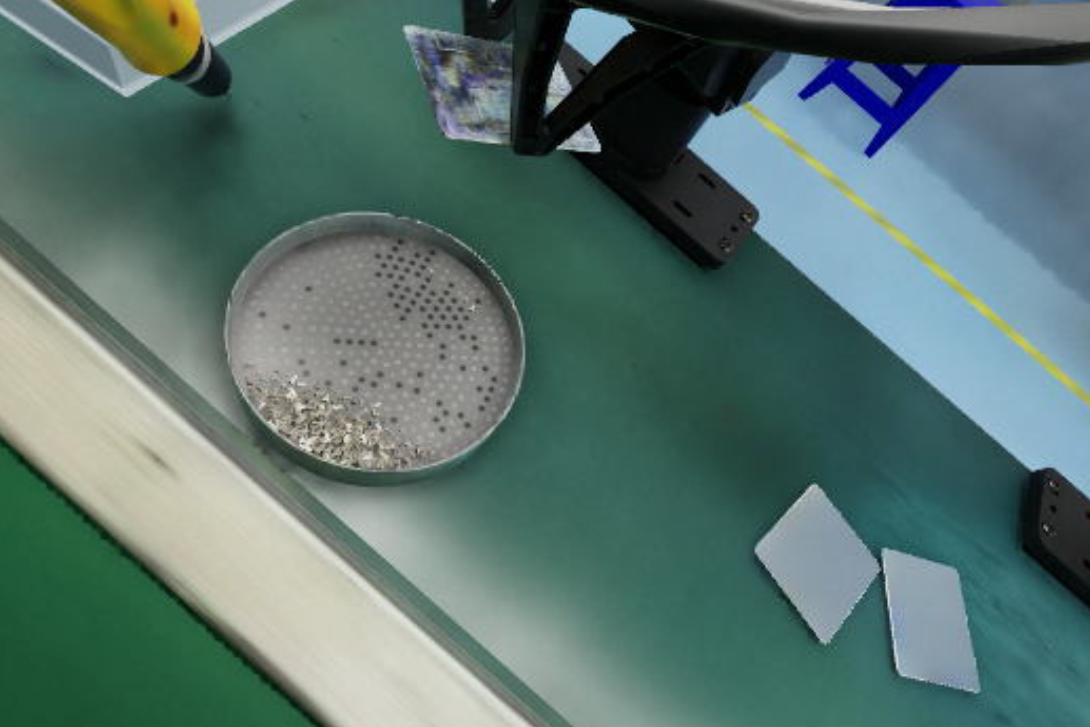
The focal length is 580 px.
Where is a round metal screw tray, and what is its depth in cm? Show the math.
Pixel: (431, 361)
Edges: (226, 349), (524, 349)
Span in the image = 524 - 226 = 298 px
Physical span: about 13.2 cm
Depth = focal length * physical span / span in the image = 580 * 13.2 / 298 = 25.7 cm
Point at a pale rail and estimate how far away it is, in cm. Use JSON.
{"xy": [197, 500], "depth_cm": 22.1}
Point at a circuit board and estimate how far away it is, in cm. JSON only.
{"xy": [441, 57], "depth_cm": 21.3}
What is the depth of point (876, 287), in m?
1.856
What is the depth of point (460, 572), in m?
0.250
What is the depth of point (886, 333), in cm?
177.6
